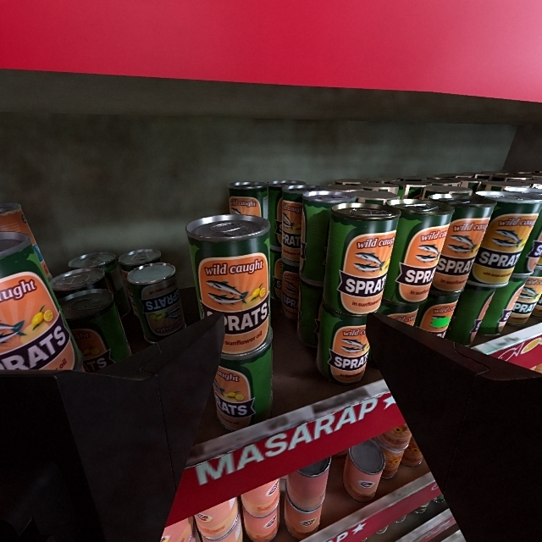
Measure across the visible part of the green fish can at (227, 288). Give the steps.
Physical size ≈ 10.2 cm
Edges: (227, 214), (228, 358)
Size in pixels = √((228 - 227)² + (358 - 214)²) = 144 px
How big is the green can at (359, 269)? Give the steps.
Physical size ≈ 10.1 cm
Edges: (355, 317), (366, 202)
Size in pixels = √((366 - 355)² + (317 - 202)²) = 116 px
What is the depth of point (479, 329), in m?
0.326
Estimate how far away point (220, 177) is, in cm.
39.0
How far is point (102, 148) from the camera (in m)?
0.328
